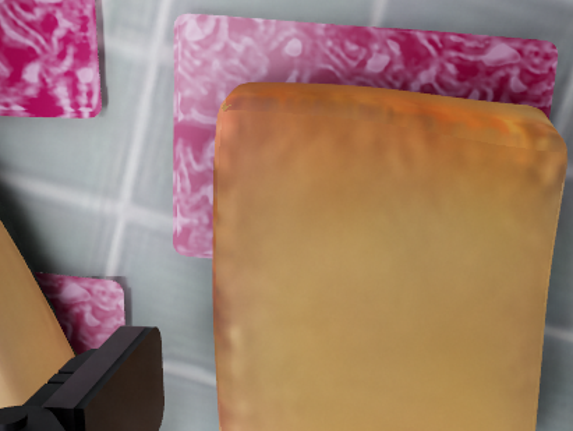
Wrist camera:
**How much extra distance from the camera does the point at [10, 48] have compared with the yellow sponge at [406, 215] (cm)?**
Around 3 cm.

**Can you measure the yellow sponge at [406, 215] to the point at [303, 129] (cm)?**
Around 3 cm.

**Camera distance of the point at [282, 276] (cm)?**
Around 15 cm.

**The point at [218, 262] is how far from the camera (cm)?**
Around 15 cm.

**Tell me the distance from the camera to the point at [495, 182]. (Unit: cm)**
Around 14 cm.

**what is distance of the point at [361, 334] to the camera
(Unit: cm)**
Around 15 cm.

